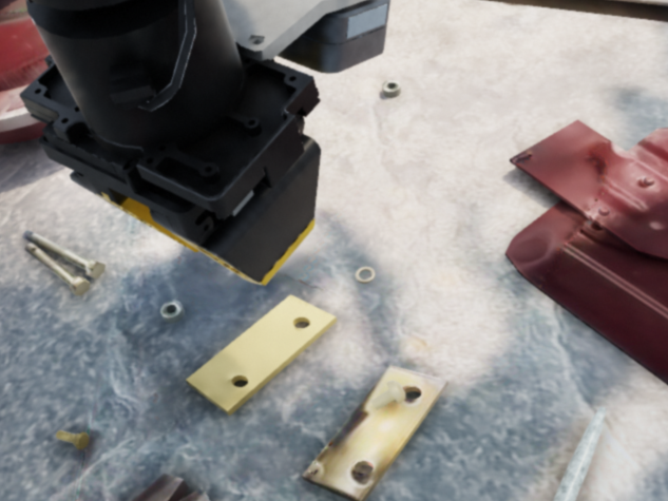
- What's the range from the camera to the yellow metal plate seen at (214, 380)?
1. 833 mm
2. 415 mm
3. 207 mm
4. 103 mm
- 2. 415 mm
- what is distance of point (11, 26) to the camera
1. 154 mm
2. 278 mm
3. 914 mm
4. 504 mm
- 4. 504 mm
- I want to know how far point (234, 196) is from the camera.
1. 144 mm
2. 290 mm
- 2. 290 mm
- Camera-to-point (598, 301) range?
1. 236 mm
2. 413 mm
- 2. 413 mm
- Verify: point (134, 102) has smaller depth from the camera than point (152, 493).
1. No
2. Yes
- 2. Yes
